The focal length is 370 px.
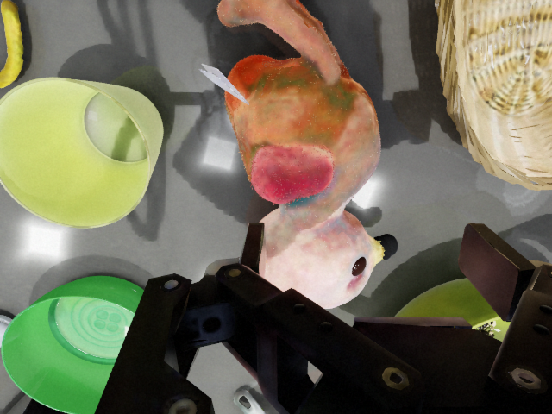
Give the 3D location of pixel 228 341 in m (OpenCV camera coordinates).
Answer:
(-0.015, 0.043, 0.118)

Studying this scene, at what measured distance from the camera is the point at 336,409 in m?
0.074

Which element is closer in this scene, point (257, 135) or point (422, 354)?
point (422, 354)

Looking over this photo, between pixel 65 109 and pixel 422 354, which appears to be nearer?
pixel 422 354

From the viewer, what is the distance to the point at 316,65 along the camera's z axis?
0.655ft

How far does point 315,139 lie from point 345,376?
0.149 metres

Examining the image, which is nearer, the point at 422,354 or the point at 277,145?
the point at 422,354

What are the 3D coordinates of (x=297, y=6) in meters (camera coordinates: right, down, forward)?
(0.012, -0.118, 0.216)

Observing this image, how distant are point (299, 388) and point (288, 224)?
14.1cm

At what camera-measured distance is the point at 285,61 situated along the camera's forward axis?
208 mm

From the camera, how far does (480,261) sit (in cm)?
14.3

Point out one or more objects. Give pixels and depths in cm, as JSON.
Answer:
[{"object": "yellow cup", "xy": [80, 127], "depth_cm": 25.3}, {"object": "yellow knitted cloth", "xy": [13, 71], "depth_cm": 22.7}]

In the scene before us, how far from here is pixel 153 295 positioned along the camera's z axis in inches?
4.08

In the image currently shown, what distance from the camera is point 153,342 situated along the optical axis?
0.087 meters

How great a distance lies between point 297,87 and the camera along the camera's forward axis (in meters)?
0.196

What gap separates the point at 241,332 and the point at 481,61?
25.1cm

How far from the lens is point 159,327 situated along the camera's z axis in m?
0.092

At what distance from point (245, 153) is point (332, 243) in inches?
3.10
